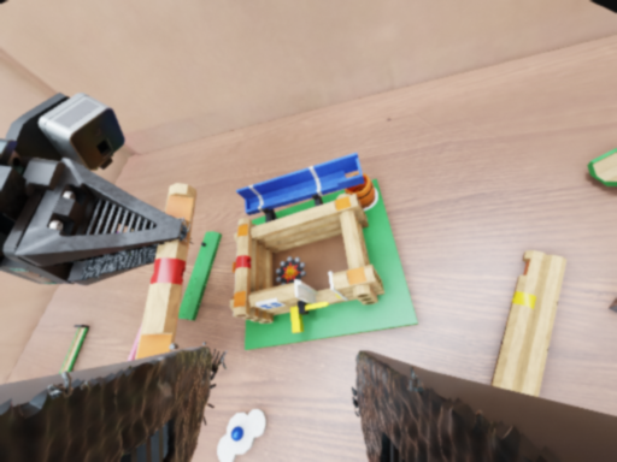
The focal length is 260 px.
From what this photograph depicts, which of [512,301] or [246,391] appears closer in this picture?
[512,301]

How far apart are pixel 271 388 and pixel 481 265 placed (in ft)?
1.05

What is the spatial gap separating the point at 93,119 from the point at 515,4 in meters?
0.54

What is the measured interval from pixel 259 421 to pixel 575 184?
0.50 m

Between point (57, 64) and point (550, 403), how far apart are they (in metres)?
0.91

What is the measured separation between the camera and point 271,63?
0.51 meters

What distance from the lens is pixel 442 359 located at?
29.6cm

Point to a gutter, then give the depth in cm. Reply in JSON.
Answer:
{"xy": [330, 171], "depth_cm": 37.0}

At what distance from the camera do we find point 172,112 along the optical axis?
2.185 feet

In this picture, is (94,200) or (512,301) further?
(512,301)

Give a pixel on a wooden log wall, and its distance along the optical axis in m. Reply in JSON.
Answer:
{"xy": [522, 333], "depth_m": 0.262}

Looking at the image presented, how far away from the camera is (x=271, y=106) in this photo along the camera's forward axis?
23.58 inches

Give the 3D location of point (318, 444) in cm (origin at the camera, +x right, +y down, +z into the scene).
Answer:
(1.2, 25.5, 30.9)

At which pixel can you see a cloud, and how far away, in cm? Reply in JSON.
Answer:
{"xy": [253, 426], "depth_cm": 34.1}

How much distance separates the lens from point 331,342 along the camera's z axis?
0.35m

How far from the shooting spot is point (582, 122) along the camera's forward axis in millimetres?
346

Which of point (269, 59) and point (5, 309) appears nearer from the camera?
point (269, 59)

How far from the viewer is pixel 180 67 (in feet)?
1.80

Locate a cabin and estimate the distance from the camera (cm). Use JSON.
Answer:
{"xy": [353, 271], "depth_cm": 30.5}

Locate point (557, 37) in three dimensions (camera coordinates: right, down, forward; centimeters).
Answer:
(37.9, -29.4, 39.4)

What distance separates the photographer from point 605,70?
363mm
